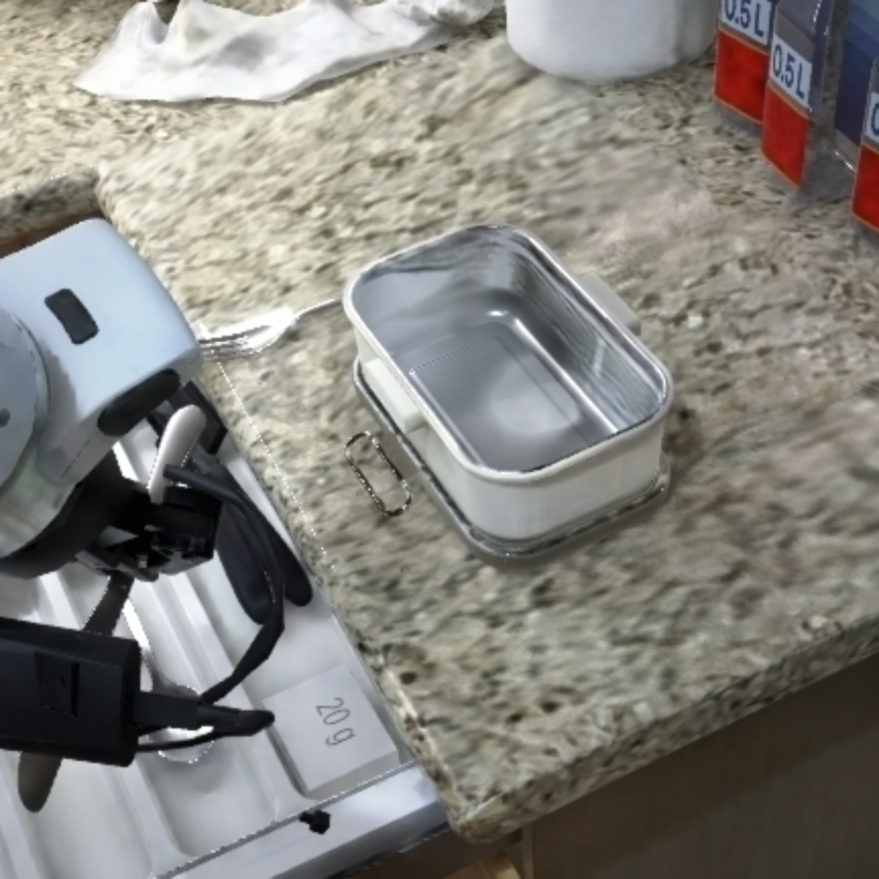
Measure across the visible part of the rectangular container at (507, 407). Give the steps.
Real size ≈ 13.5 cm
Edges: (413, 443), (618, 296)
Size in pixels = √((618 − 413)² + (443 − 296)²) = 252 px
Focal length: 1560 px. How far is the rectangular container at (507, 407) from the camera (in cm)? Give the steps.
Depth = focal length × real size / size in pixels = 1560 × 13.5 / 252 = 83.6 cm
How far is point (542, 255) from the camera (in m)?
0.865
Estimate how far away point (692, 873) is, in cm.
92.0
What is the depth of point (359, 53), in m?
1.145
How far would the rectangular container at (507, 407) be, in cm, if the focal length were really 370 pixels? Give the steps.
Depth = focal length × real size / size in pixels = 370 × 13.5 / 252 = 19.8 cm
